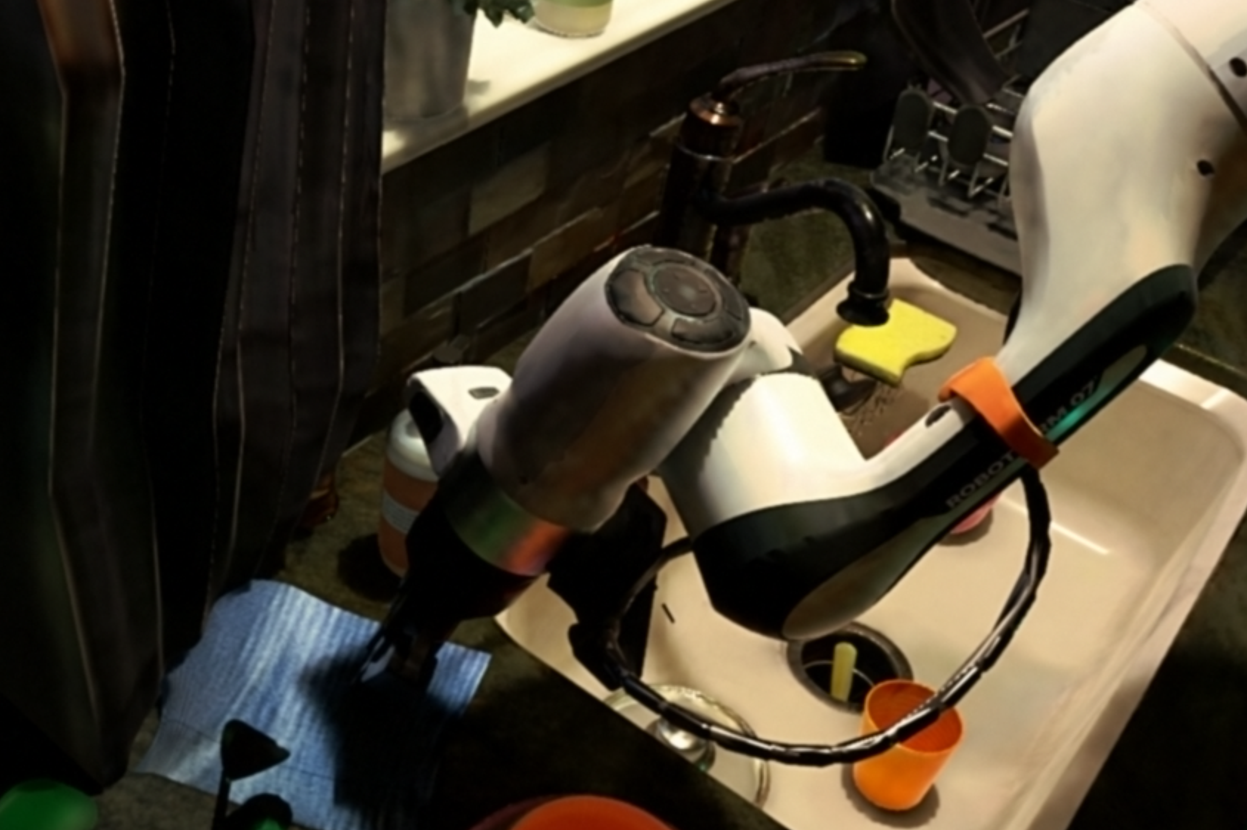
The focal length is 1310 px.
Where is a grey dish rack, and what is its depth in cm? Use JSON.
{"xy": [989, 229], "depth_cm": 132.6}
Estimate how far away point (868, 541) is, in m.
0.607
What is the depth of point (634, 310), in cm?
59.7
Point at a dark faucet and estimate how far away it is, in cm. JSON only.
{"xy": [711, 127], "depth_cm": 100.6}
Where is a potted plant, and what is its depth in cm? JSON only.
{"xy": [433, 33], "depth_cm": 83.0}
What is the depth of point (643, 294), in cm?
60.1
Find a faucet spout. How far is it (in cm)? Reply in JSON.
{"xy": [706, 201], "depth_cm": 103.2}
